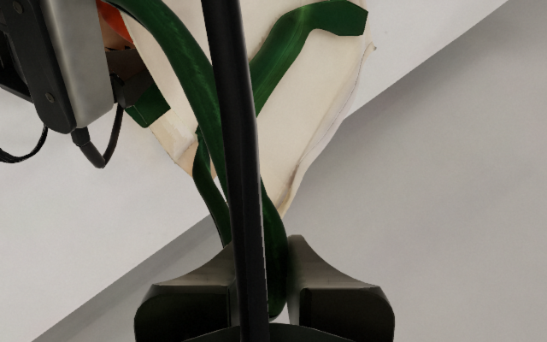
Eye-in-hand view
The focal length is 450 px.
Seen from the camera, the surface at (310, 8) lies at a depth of 0.373 metres.
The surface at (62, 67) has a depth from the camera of 0.221 metres.
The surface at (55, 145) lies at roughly 0.422 metres from the camera.
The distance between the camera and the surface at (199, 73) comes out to 0.167 metres.
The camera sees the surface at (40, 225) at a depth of 0.465 metres.
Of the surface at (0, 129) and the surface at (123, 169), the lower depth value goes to the surface at (0, 129).
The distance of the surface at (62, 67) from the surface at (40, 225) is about 0.300 metres.
